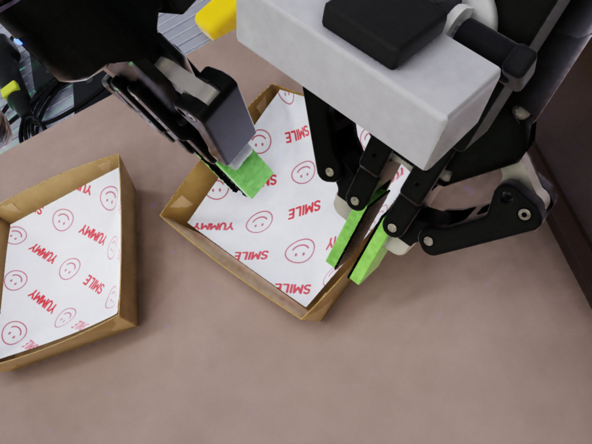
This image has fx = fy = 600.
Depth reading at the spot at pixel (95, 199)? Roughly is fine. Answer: About 47cm.
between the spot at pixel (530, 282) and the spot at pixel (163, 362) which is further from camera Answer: The spot at pixel (163, 362).
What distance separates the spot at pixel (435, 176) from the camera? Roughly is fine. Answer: About 26cm.
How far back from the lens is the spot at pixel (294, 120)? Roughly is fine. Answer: About 43cm.
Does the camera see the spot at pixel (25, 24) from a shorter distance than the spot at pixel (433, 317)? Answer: Yep.
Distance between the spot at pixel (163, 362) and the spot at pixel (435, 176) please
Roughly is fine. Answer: About 23cm.
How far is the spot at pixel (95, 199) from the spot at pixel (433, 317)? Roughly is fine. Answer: About 28cm.
